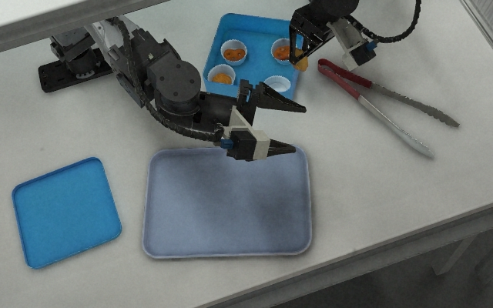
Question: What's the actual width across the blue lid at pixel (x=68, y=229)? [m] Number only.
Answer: 0.188

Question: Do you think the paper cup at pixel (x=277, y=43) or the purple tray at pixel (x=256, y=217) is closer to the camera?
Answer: purple tray

